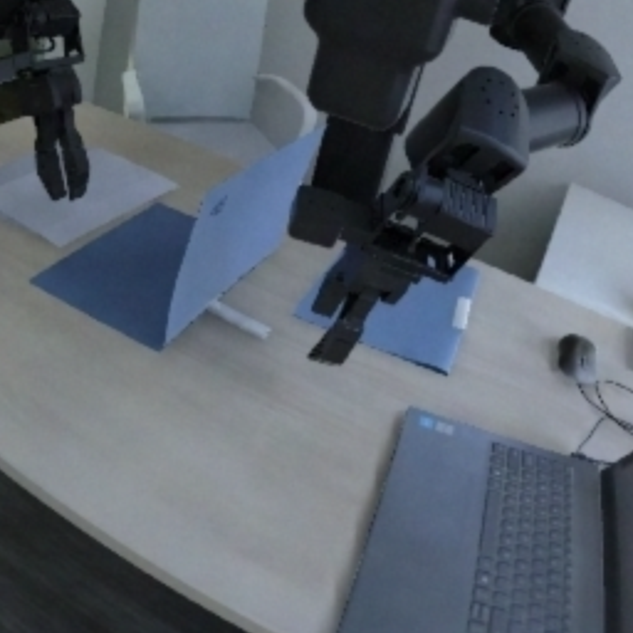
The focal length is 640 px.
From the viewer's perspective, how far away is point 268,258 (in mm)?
991

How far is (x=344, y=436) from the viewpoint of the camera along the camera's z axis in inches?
28.35

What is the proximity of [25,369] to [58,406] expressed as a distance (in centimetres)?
7.1

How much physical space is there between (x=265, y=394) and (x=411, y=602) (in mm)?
303

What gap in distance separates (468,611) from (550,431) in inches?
12.86

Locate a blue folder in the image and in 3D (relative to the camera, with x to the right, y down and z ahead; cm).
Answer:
(243,213), at (-9.0, -12.4, 77.6)

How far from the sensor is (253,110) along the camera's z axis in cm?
232.1

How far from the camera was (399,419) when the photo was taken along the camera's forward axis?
760 mm

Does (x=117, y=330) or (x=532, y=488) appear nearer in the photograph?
(x=532, y=488)

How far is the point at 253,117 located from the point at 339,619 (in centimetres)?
208.5

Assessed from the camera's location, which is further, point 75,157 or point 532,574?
point 75,157

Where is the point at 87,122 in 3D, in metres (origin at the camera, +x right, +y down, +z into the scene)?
(-0.496, -0.404, 1.276)

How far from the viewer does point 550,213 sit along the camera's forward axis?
1996mm

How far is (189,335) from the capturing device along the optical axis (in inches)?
31.75

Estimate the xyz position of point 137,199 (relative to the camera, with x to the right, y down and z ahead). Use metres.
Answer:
(-0.305, -0.194, 1.049)

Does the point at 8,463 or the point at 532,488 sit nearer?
the point at 8,463

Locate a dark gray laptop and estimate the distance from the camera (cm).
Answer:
(478, 557), 59.1 cm

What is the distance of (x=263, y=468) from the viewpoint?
659 millimetres

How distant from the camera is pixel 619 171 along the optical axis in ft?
5.993
